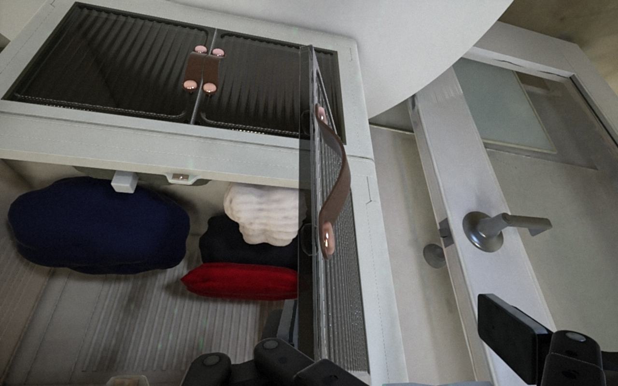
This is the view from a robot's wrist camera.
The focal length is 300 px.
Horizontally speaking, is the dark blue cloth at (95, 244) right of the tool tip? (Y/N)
N.
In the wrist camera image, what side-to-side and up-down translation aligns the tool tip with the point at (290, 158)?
Left by 6.6 cm / up by 8.9 cm.
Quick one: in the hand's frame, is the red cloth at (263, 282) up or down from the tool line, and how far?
Down by 7.9 cm.
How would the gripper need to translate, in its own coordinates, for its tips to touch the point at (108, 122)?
Left by 26.7 cm / up by 12.7 cm / forward by 17.8 cm.
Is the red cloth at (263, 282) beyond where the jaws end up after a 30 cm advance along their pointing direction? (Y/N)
N.
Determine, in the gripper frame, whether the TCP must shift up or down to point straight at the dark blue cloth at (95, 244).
Down.
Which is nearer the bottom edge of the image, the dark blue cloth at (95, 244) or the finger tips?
The finger tips.
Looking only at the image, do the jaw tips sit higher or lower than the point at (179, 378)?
Higher.
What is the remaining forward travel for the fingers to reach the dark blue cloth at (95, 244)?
Roughly 19.4 cm.
